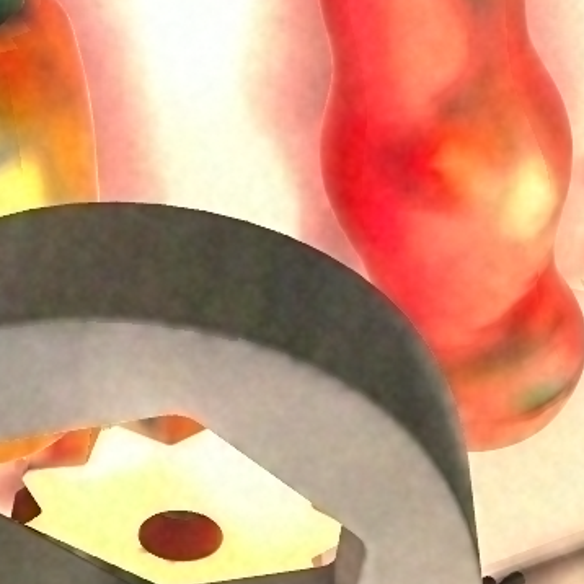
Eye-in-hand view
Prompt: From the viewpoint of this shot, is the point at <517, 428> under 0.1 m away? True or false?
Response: False

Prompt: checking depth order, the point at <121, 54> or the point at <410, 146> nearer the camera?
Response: It's the point at <410, 146>.

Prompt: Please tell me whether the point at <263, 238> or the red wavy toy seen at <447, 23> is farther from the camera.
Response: The more distant is the red wavy toy seen at <447, 23>.

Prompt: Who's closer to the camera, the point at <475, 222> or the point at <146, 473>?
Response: The point at <475, 222>, it seems.

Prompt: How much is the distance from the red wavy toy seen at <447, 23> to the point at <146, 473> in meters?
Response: Around 0.092 m.

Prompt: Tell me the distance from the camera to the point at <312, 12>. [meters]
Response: I'd say 0.144 m.

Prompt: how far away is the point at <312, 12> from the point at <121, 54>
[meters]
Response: approx 0.023 m

